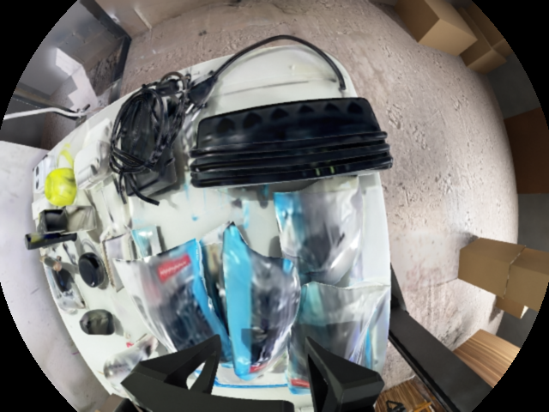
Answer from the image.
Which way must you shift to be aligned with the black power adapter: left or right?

left

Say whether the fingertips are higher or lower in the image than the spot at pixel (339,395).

Higher.

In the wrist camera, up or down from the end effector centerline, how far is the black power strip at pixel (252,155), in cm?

up 14.4

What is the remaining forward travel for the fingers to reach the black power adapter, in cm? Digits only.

4.5

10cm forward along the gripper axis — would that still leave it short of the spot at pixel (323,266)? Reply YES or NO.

NO.

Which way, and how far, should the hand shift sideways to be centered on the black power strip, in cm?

left 1.0

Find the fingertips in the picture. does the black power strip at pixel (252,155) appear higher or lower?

Higher.

